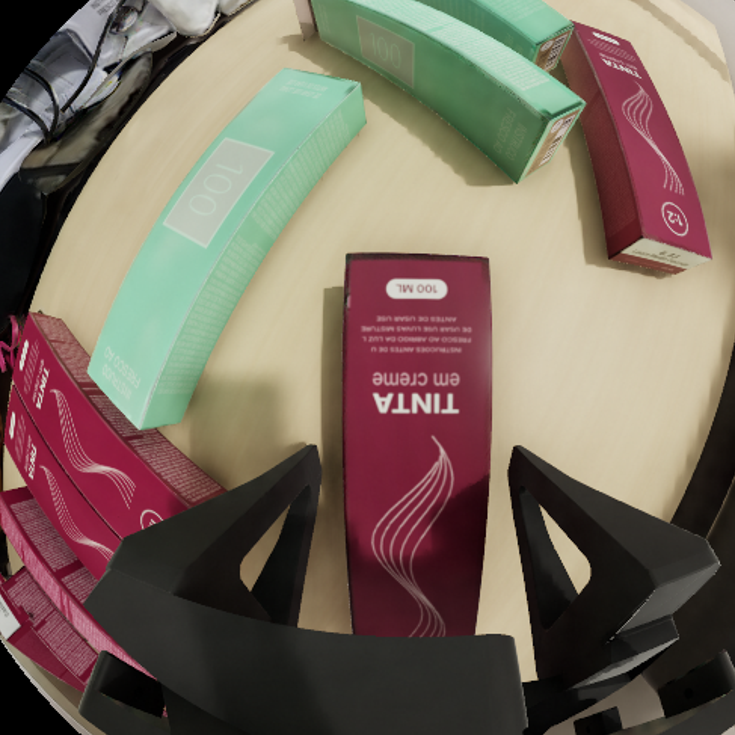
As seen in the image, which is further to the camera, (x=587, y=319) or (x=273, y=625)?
(x=587, y=319)

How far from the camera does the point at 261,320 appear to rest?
0.144 meters

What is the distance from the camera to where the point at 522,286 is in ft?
0.427

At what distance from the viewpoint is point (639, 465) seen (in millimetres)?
118

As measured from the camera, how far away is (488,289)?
0.102 metres

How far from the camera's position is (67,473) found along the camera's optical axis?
4.89 inches

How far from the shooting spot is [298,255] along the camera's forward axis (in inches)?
5.63

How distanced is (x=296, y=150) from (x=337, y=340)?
0.081 m

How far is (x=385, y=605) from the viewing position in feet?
0.332

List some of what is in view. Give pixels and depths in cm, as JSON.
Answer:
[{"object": "green box", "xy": [196, 295], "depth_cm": 11.6}, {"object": "dark magenta box", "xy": [417, 578], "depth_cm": 10.0}]

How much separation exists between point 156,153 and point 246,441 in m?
0.193

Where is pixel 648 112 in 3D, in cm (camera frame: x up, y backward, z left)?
(13.7, -9.5, -13.9)

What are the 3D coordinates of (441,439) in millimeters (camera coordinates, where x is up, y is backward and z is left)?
(-23, -102, -23)

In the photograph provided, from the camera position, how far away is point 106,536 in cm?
12.0

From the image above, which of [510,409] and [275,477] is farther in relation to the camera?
[510,409]

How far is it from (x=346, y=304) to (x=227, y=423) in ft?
0.266

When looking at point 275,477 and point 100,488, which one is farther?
point 100,488

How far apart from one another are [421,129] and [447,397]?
0.443 ft
